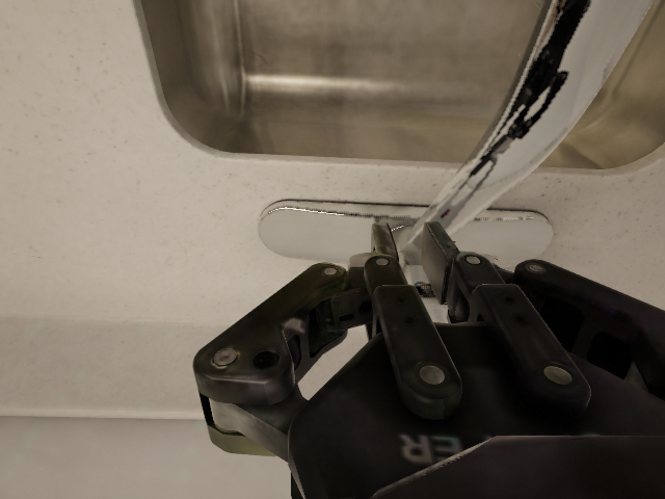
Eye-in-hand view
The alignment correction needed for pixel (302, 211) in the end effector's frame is 2.2 in to the left and 1.3 in down.
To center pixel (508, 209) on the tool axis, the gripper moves 4.5 in to the right and 1.4 in down.
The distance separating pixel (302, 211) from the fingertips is 5.6 in.
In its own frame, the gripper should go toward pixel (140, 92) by 6.4 in to the left and 2.2 in up.
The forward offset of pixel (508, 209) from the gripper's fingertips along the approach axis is 5.5 in.
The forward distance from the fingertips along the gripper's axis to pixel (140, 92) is 4.5 in.
